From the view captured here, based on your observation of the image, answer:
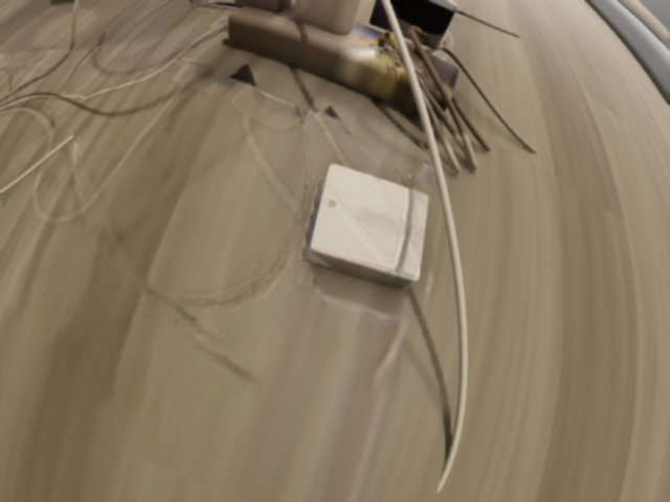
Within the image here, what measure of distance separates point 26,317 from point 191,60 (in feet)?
0.71

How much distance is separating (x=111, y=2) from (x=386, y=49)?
0.34 metres

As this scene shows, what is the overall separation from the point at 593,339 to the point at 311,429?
201mm

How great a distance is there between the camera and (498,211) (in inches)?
7.95

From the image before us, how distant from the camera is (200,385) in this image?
130mm

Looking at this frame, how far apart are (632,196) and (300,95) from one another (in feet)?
1.23

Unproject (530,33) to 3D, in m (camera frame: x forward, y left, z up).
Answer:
(0.391, -0.324, 0.360)

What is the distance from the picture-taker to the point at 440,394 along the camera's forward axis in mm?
147

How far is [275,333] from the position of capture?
146mm

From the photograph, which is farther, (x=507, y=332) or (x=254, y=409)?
(x=507, y=332)

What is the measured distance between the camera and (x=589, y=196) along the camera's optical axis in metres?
0.24

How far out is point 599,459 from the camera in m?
0.14

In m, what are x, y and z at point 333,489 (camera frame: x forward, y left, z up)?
(0.121, 0.001, -0.108)

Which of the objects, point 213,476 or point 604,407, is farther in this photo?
point 604,407

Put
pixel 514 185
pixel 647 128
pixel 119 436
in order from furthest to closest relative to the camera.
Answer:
1. pixel 647 128
2. pixel 514 185
3. pixel 119 436

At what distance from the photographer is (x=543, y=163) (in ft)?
0.78

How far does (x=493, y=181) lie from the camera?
0.21 metres
